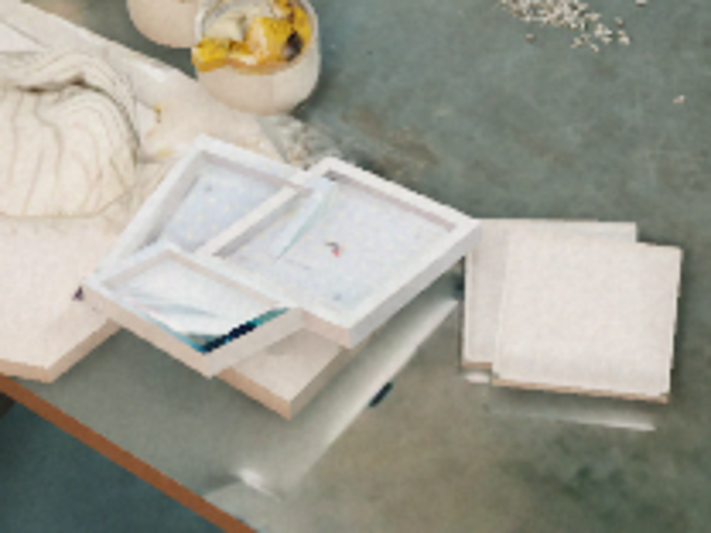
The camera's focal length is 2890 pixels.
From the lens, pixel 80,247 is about 1.98 metres away.
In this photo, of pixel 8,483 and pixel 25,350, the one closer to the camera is pixel 25,350.
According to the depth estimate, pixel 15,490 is 2.80 metres from the camera.
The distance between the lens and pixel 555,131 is 2.06 metres.
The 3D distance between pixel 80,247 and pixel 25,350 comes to 0.09 metres.
